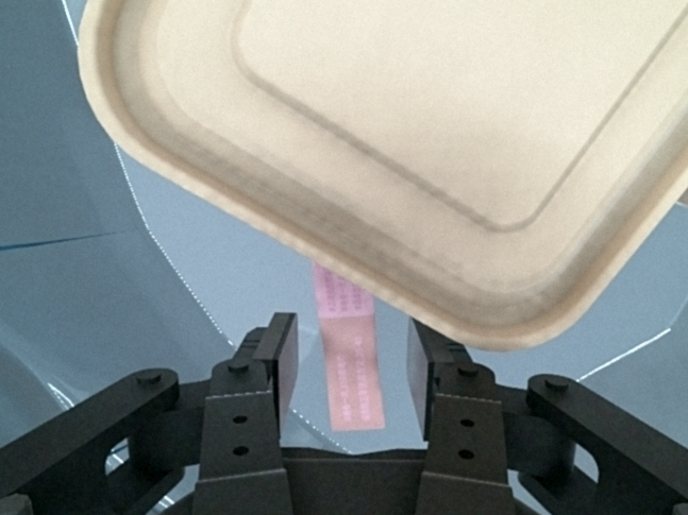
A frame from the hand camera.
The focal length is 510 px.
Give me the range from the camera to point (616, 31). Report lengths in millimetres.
93
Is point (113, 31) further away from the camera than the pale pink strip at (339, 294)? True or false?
false
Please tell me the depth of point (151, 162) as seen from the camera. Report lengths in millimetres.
109
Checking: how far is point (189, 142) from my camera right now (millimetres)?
113
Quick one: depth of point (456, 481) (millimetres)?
68
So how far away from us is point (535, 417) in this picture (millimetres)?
106
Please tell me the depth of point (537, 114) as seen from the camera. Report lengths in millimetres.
98
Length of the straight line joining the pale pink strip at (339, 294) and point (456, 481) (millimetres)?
92
